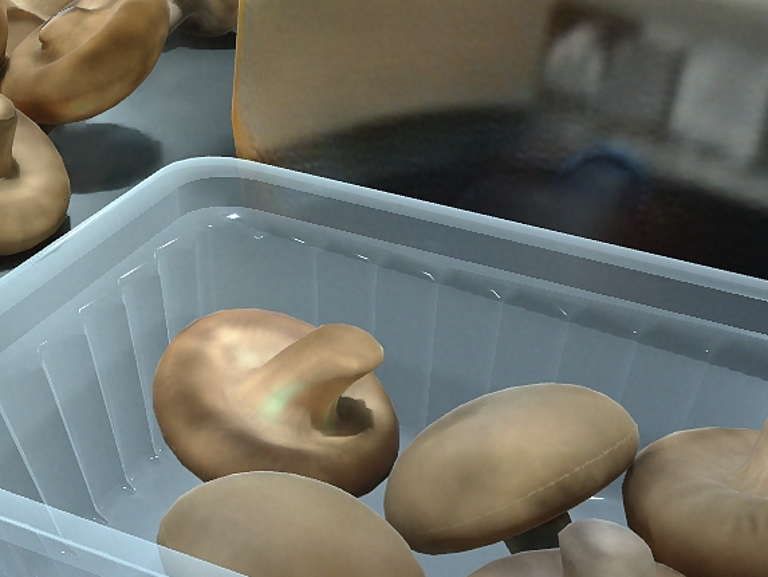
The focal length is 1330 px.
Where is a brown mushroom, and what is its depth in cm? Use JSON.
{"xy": [571, 438], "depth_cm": 20.1}
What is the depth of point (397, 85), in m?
0.29
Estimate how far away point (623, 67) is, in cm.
26.6
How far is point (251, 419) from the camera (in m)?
0.23
